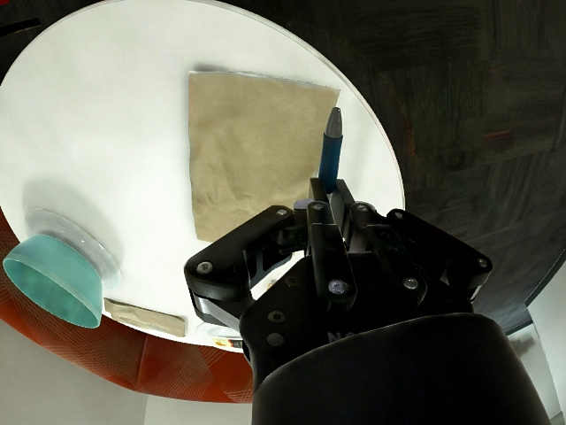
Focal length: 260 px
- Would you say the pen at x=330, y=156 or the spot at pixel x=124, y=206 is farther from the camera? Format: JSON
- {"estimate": "spot at pixel x=124, y=206"}
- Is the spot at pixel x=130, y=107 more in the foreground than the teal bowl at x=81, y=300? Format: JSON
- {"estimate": true}
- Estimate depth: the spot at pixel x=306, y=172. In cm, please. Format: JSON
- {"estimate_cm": 21.4}
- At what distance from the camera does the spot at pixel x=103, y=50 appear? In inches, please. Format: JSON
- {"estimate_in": 5.5}
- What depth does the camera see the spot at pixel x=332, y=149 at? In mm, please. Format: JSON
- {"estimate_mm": 142}
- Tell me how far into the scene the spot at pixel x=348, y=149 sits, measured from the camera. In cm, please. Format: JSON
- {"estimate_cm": 20.5}
